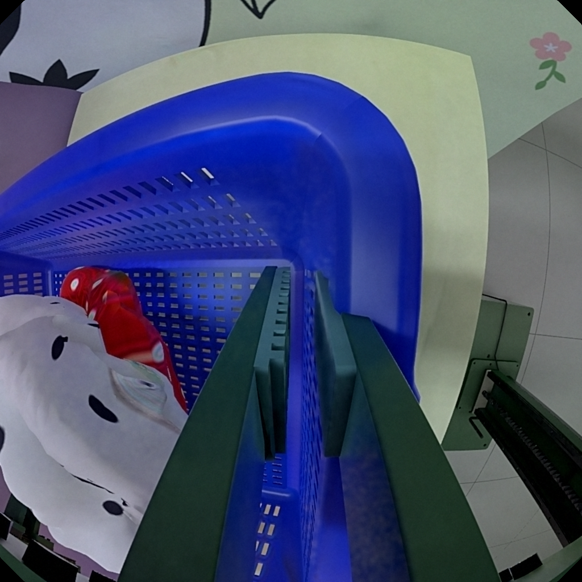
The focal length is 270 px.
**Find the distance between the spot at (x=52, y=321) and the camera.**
Around 92 millimetres

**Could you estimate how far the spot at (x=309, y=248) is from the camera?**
Around 111 millimetres

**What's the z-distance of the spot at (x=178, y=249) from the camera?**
Around 160 millimetres

